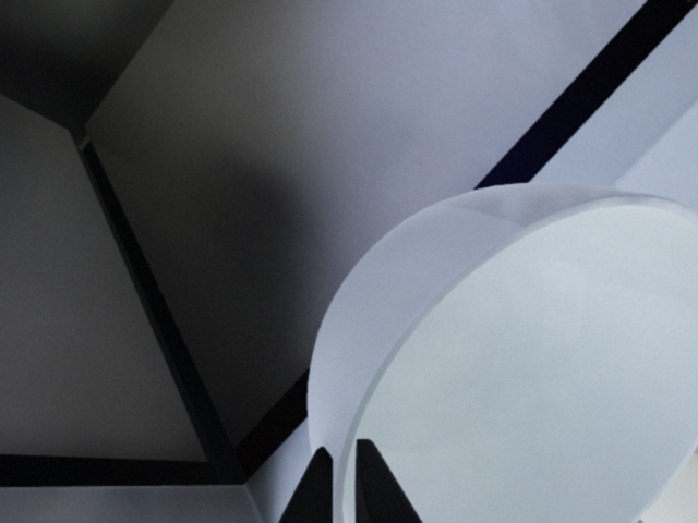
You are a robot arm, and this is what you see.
Of the spot at (x=552, y=192) and the spot at (x=534, y=459), which one is farther from the camera?
The spot at (x=534, y=459).
checking depth order, the spot at (x=485, y=455) or the spot at (x=608, y=247) nearer the camera?
The spot at (x=608, y=247).
Tell me the distance from the camera to the spot at (x=494, y=282). Write numbers in words.
One hundred seventy-one millimetres.
Is it more than 90 millimetres from the camera to the spot at (x=516, y=324)? (yes/no)
Yes.
How far does the spot at (x=608, y=247) sit from the spot at (x=516, y=324)? Write numbers in words.
Forty-one millimetres.
Estimate depth: the spot at (x=645, y=444). Write numbers in words.
One hundred fifty-nine millimetres.
